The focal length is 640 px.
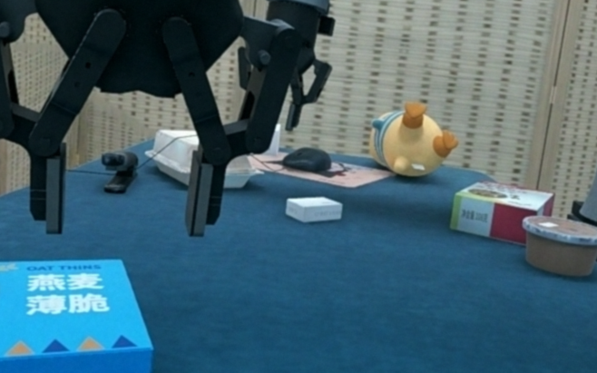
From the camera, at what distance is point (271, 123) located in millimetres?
291

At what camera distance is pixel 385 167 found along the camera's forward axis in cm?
129.1

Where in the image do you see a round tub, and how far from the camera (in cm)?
[562, 253], 68.4 cm

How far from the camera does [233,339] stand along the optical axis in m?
0.457

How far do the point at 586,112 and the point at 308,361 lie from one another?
5.076 ft

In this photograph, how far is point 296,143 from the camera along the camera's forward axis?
1757 mm

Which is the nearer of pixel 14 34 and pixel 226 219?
pixel 14 34

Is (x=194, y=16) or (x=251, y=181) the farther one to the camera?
(x=251, y=181)

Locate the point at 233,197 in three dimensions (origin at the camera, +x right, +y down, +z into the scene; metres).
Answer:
(-0.090, 0.015, 0.890)

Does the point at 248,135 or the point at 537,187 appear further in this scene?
the point at 537,187

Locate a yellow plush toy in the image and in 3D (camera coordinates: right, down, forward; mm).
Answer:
(399, 138), at (181, -86, 1146)

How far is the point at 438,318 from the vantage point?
0.537m

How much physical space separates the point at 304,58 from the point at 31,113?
639mm

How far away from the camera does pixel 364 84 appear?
1722 millimetres

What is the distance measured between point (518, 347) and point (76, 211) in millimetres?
497

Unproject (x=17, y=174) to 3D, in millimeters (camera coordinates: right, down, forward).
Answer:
(-627, -27, 1433)

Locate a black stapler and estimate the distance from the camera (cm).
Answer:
(122,182), 87.1 cm

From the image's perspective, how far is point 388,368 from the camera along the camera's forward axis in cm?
43.8

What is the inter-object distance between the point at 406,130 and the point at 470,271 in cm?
48.6

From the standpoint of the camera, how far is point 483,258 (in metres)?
0.725
